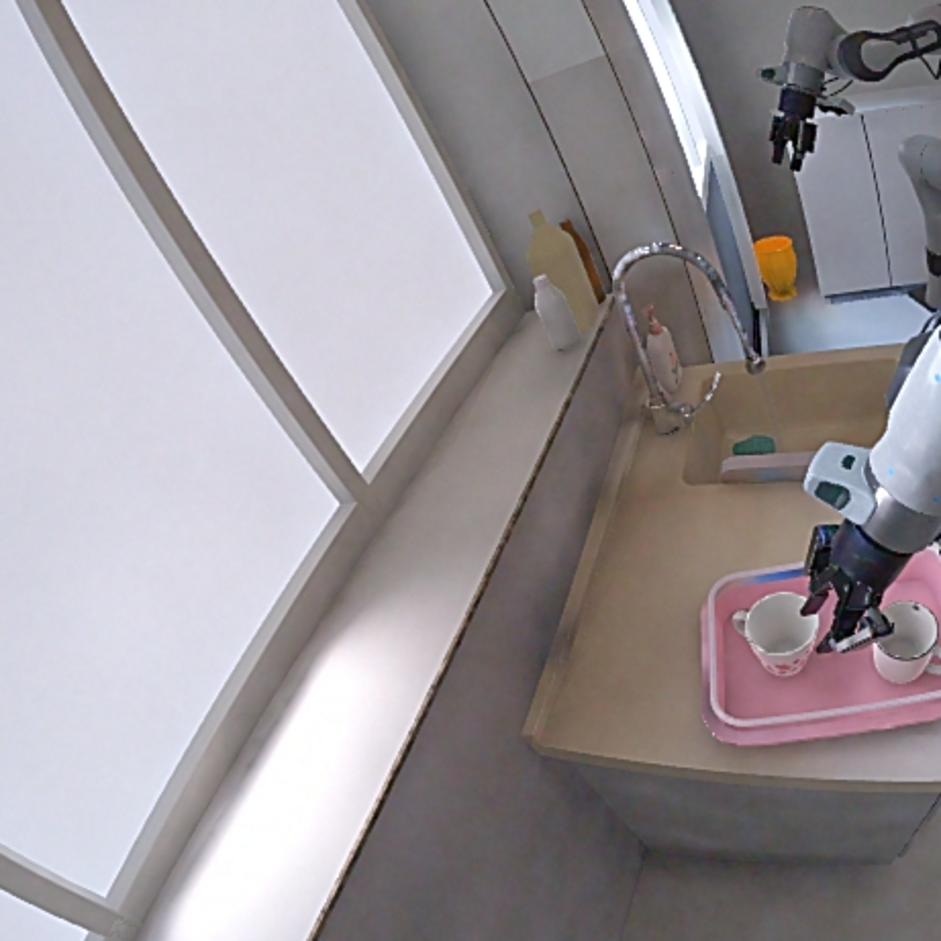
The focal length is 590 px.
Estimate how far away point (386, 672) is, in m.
0.65
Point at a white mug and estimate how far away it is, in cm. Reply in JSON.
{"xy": [766, 633], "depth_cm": 67.8}
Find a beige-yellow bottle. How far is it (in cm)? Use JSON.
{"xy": [576, 288], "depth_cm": 110.7}
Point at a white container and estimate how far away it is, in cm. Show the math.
Location: (548, 301)
Opposite edges: (539, 275), (569, 346)
Apparent size = √((569 − 539)² + (346 − 275)²) = 77 px
Actual size ≈ 15.0 cm
Depth = focal length × actual size / apparent size = 590 × 15.0 / 77 = 114.9 cm
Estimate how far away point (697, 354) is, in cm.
126.8
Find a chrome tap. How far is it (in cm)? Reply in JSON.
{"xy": [678, 417], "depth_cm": 106.7}
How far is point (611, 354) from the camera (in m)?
1.18
